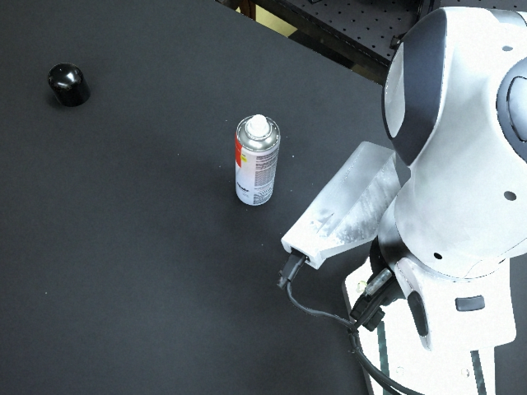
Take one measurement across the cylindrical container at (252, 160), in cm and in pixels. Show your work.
Actual size: about 5.1 cm
Opposite edges: (235, 160), (277, 160)
Apparent size = 277 - 235 = 42 px
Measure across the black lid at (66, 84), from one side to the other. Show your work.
Actual size: about 5.1 cm
Opposite edges: (53, 92), (84, 76)
Apparent size = sqrt((84 - 53)^2 + (92 - 76)^2) = 35 px
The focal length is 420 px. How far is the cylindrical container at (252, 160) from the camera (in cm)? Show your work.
Distance from the camera = focal length * actual size / apparent size = 420 * 5.1 / 42 = 51.0 cm
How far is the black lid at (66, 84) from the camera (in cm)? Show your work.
Distance from the camera = focal length * actual size / apparent size = 420 * 5.1 / 35 = 61.2 cm
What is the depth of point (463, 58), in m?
0.247
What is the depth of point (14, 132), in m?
0.633
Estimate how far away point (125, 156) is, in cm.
62.3
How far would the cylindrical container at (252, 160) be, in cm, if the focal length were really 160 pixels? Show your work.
Distance from the camera = focal length * actual size / apparent size = 160 * 5.1 / 42 = 19.4 cm
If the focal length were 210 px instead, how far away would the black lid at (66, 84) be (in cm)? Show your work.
Distance from the camera = focal length * actual size / apparent size = 210 * 5.1 / 35 = 30.6 cm
